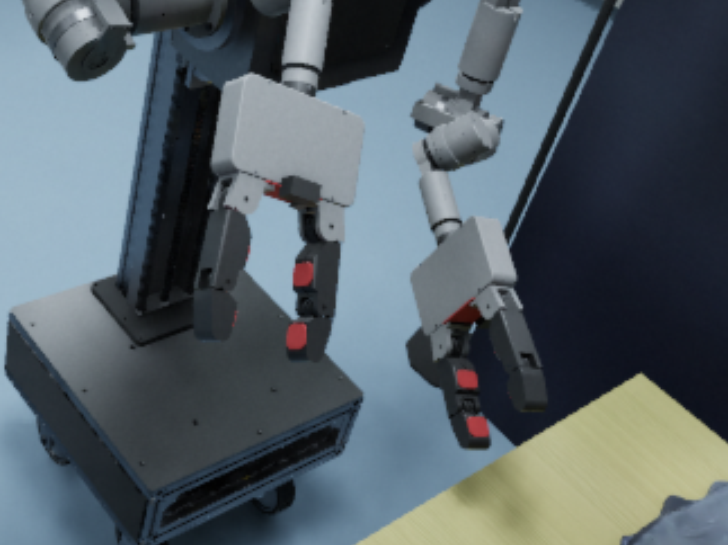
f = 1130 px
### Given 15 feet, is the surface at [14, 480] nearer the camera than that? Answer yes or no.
Yes

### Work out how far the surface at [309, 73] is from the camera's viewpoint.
4.3 feet

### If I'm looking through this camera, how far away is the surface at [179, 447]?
6.6 feet

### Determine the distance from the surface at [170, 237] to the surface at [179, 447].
1.3 feet

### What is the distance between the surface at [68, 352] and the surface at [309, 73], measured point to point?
3.4 feet

